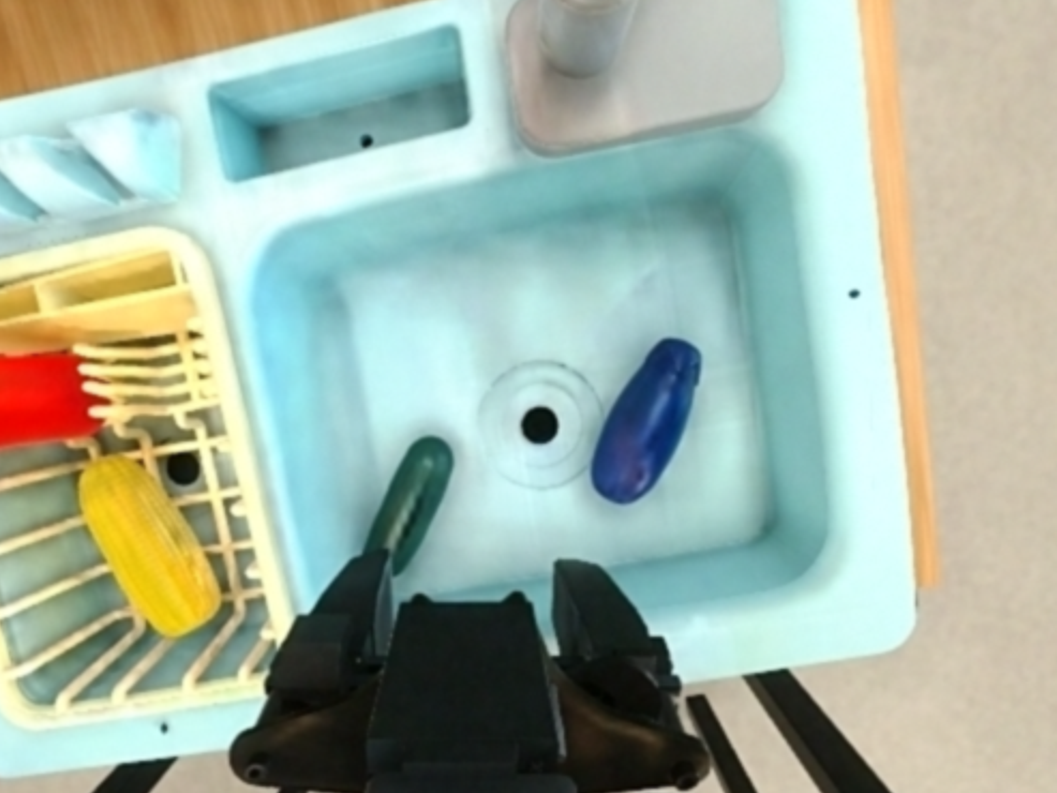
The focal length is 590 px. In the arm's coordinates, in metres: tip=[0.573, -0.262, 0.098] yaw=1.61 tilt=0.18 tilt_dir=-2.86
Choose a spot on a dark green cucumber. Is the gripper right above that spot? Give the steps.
Dark green cucumber: pixel (410, 513)
Spot straight below the gripper: (487, 510)
Gap right in the image ≈ -0.033 m
Gap up in the image ≈ 0.006 m
Image right, in the arm's axes = (cos(yaw), sin(yaw)) = (cos(1.61), sin(1.61)) = (-0.039, 0.999)
Image up, in the arm's axes = (-sin(yaw), cos(yaw)) = (-0.999, -0.039)
Move = gap right * image right + gap up * image up = -0.033 * (-0.039, 0.999) + 0.006 * (-0.999, -0.039) = (-0.005, -0.033) m
New position = tip + move = (0.573, -0.262) + (-0.005, -0.033) = (0.568, -0.295) m
Length of the move = sqrt((-0.005)^2 + (-0.033)^2) = 0.033 m
Lined up (within 0.02 m)? 0.033 >= 0.02, so no
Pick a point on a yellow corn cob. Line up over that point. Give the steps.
Yellow corn cob: pixel (176, 594)
Spot straight below the gripper: (487, 510)
Gap right in the image ≈ -0.132 m
Gap up in the image ≈ -0.027 m
Image right, in the arm's axes = (cos(yaw), sin(yaw)) = (cos(1.61), sin(1.61)) = (-0.039, 0.999)
Image up, in the arm's axes = (-sin(yaw), cos(yaw)) = (-0.999, -0.039)
Move = gap right * image right + gap up * image up = -0.132 * (-0.039, 0.999) + (-0.027) * (-0.999, -0.039) = (0.032, -0.131) m
New position = tip + move = (0.573, -0.262) + (0.032, -0.131) = (0.605, -0.393) m
Length of the move = sqrt(0.032^2 + (-0.131)^2) = 0.135 m
Lined up before moving (within 0.02 m)? 0.135 >= 0.02, so no
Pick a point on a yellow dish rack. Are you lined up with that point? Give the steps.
Yellow dish rack: pixel (146, 273)
Spot straight below the gripper: (487, 510)
Gap right in the image ≈ -0.133 m
Gap up in the image ≈ 0.107 m
Image right, in the arm's axes = (cos(yaw), sin(yaw)) = (cos(1.61), sin(1.61)) = (-0.039, 0.999)
Image up, in the arm's axes = (-sin(yaw), cos(yaw)) = (-0.999, -0.039)
Move = gap right * image right + gap up * image up = -0.133 * (-0.039, 0.999) + 0.107 * (-0.999, -0.039) = (-0.102, -0.137) m
New position = tip + move = (0.573, -0.262) + (-0.102, -0.137) = (0.471, -0.399) m
Length of the move = sqrt((-0.102)^2 + (-0.137)^2) = 0.171 m
Lined up (within 0.02 m)? 0.171 >= 0.02, so no
